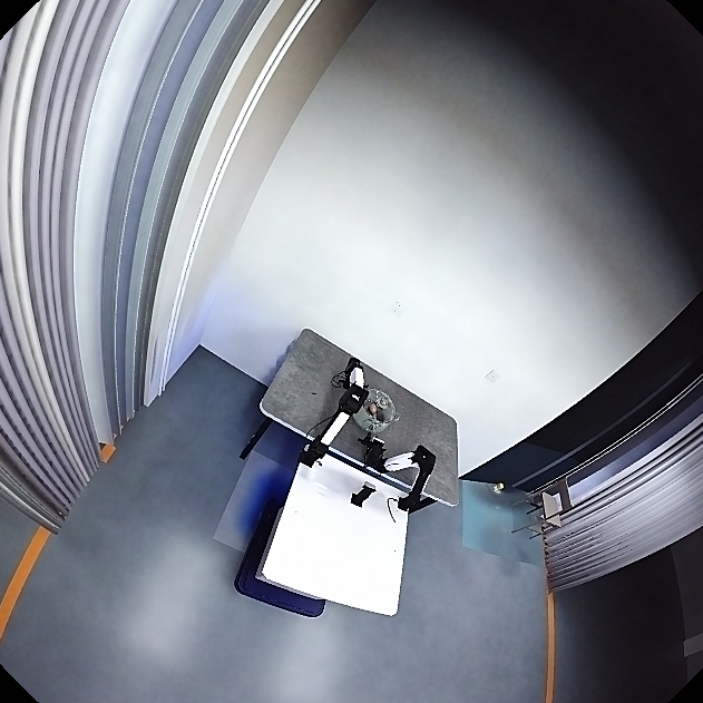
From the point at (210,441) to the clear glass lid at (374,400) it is 1.19 metres.
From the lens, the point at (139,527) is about 1.42 metres away.
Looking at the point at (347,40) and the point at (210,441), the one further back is the point at (210,441).
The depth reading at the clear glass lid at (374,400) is 1.84 metres.
